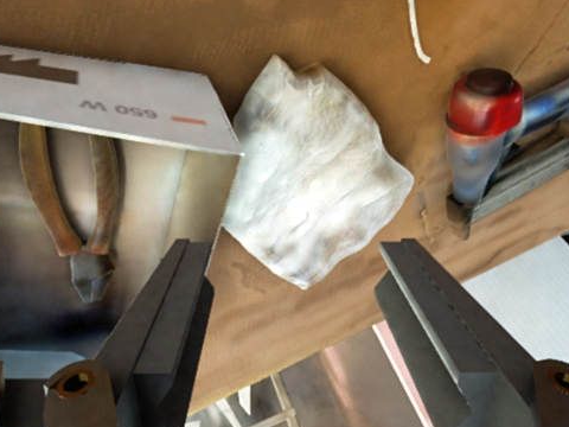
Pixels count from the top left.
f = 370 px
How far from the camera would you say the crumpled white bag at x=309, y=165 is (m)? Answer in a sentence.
From the lens, the crumpled white bag at x=309, y=165 is about 0.307 metres away.

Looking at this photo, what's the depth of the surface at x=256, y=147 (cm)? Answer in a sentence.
The surface at x=256, y=147 sits 27.9 centimetres from the camera.

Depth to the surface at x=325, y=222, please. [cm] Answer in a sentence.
The camera sees the surface at x=325, y=222 at a depth of 35.0 centimetres.

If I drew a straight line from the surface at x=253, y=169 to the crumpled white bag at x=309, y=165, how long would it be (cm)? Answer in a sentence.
The actual distance between the surface at x=253, y=169 and the crumpled white bag at x=309, y=165 is close to 4.9 centimetres.

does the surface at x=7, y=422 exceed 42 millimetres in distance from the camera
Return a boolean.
true

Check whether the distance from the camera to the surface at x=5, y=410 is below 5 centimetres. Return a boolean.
false

